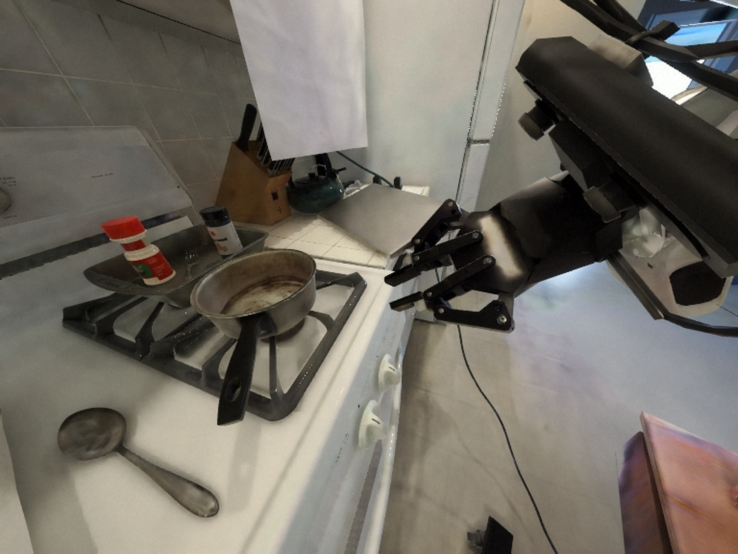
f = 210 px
Need the closer of the stove burner grate seen at (259, 406) and the small saucepan seen at (245, 303) to the camera. Answer: The stove burner grate
What distance is there between the stove burner grate seen at (259, 406) and the stove knob seen at (386, 371)? Answer: 6.6 inches
Estimate the camera's range to the metal spoon seen at (77, 431). Answer: 8.5 inches
What distance is the spot at pixel (149, 12) from the camera at? Answer: 19.5 inches
